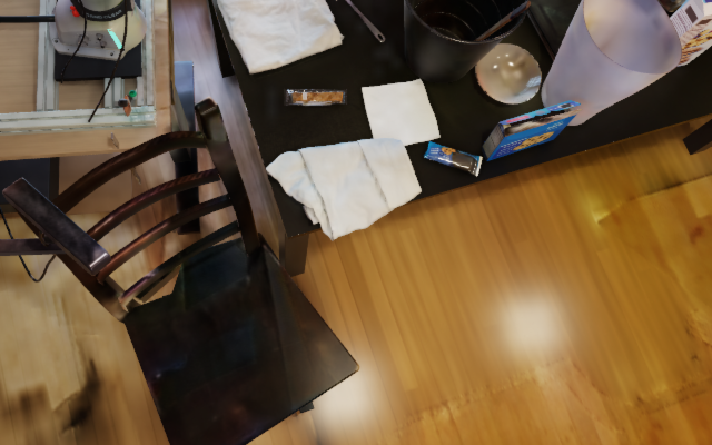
how far is it the point at (482,309) to the blue small packet near (473,164)

~0.84 m

What's the distance to the white folded cloth near (359,181) from the camera position?

~1.48 m

Depth of the blue small packet near (473,164) from the viewer?

~1.54 m

Which object has the greater depth, the white square napkin near (404,119) or the point at (482,309)?

the point at (482,309)

What distance is the point at (681,350) from the camera at?

~2.26 m

